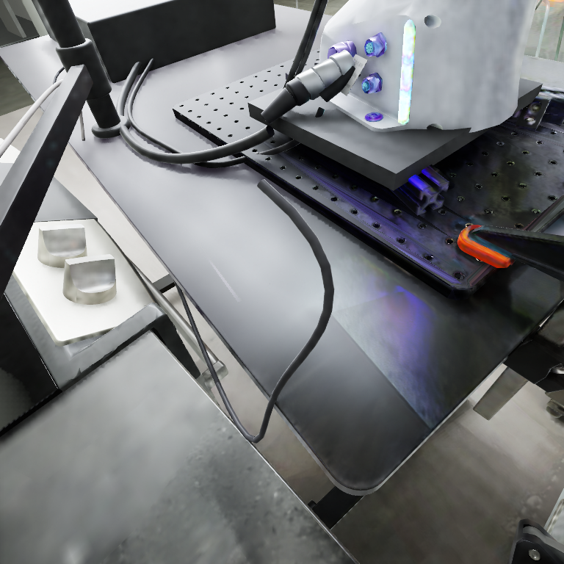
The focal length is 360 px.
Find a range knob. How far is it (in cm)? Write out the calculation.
Pixel: (73, 243)
Edge pixels: (60, 224), (63, 268)
Size in the image = sqrt((63 - 60)^2 + (268 - 224)^2) = 44 px
Physical size ≈ 4.7 cm
Depth = focal length * physical size / size in the image = 360 * 4.7 / 44 = 38.5 cm
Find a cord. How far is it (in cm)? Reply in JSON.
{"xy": [159, 143], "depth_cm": 44.5}
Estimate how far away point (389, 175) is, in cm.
28.4
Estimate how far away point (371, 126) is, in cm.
32.4
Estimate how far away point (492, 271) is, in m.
0.255
